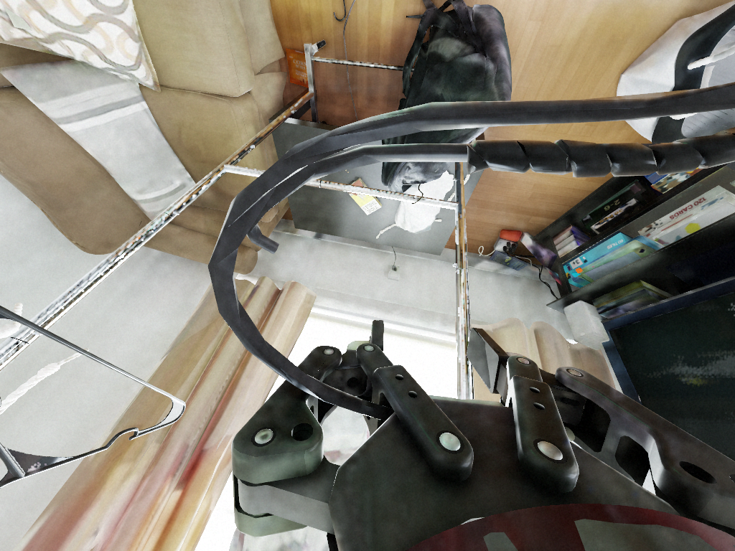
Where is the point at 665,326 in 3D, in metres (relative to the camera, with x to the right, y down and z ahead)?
(1.229, 0.212, 1.010)

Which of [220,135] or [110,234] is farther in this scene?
[110,234]

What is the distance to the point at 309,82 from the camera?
1.148 meters

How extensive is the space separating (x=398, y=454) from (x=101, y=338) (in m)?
1.996

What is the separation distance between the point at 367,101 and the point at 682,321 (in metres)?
1.685

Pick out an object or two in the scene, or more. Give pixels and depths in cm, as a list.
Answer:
- black clothes hanger [19,466]: 28.8 cm
- white rope [52,369]: 40.9 cm
- clothes rack [119,253]: 49.4 cm

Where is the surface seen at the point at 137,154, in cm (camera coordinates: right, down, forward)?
(-103.7, -54.5, 110.2)

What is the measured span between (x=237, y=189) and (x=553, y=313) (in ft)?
6.718

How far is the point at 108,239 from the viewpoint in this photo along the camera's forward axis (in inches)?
49.75

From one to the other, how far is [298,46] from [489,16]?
0.846 m

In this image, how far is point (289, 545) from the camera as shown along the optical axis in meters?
0.231

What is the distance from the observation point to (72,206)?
1.115 meters

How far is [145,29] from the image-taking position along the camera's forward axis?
2.866 feet

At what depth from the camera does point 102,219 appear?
1.211 m

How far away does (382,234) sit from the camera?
133.5 centimetres

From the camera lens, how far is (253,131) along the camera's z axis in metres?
1.082

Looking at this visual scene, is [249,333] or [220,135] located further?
[220,135]

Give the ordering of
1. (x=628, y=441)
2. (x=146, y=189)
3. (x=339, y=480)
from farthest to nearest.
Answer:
(x=146, y=189), (x=628, y=441), (x=339, y=480)
